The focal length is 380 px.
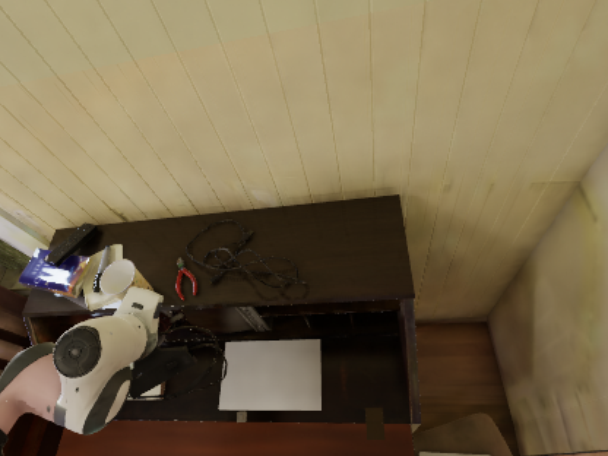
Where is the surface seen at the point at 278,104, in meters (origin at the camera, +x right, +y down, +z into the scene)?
(-0.053, -0.244, 0.757)

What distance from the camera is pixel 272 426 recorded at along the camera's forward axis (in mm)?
947

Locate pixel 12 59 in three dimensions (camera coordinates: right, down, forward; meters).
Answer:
(-0.531, -0.305, 0.667)

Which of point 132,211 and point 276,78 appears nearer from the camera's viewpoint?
point 276,78

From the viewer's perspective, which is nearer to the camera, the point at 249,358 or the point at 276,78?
the point at 276,78

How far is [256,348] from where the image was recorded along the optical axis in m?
1.062

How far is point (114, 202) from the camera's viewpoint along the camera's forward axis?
1.032 m

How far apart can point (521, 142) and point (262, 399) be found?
0.878m

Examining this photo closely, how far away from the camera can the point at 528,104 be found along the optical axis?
763mm

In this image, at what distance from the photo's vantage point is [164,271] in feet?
3.130

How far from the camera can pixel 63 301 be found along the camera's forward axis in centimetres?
95.5

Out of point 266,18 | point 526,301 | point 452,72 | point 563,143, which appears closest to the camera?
point 266,18

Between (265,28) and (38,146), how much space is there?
61.3 cm

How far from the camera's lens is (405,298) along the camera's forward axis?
0.821 m

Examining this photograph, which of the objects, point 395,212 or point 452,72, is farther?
point 395,212

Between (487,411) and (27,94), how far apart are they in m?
1.871

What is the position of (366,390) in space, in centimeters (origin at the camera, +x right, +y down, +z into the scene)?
(15.7, 42.0, 96.0)

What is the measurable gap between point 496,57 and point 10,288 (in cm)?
179.7

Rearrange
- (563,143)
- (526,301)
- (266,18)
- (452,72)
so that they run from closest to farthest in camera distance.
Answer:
(266,18) → (452,72) → (563,143) → (526,301)

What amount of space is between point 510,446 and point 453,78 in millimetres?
1489

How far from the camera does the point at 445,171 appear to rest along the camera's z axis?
92.9 cm

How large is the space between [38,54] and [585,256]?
49.73 inches

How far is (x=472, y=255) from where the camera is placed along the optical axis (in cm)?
127.4
